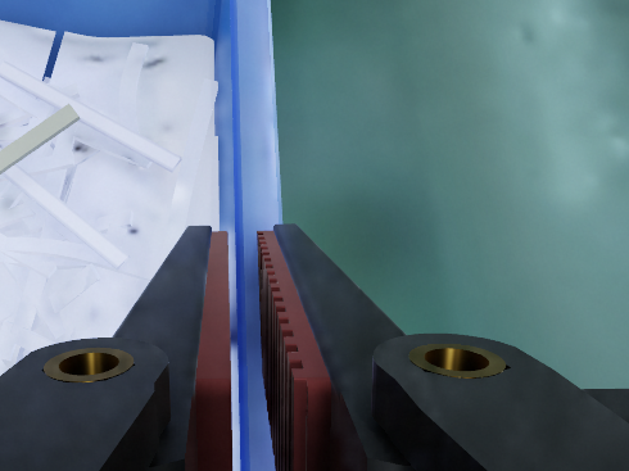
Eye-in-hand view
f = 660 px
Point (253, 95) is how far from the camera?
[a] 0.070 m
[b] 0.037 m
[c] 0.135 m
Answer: [c] 0.135 m
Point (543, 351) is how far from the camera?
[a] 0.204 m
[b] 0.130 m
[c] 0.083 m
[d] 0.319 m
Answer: [a] 0.204 m
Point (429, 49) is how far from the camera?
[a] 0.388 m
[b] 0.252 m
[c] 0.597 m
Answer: [b] 0.252 m
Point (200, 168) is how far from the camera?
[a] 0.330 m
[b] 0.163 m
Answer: [b] 0.163 m
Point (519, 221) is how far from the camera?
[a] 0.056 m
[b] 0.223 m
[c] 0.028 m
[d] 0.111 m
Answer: [b] 0.223 m
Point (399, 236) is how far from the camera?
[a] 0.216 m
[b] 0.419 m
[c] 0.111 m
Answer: [a] 0.216 m
